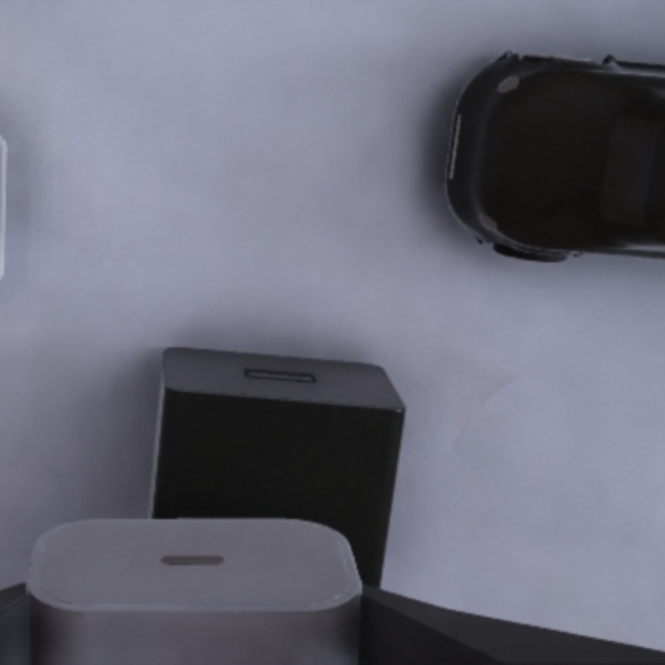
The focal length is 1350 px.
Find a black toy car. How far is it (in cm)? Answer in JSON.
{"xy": [579, 187], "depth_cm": 22.2}
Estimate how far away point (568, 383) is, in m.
0.253
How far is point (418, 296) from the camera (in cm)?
24.9
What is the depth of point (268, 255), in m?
0.247
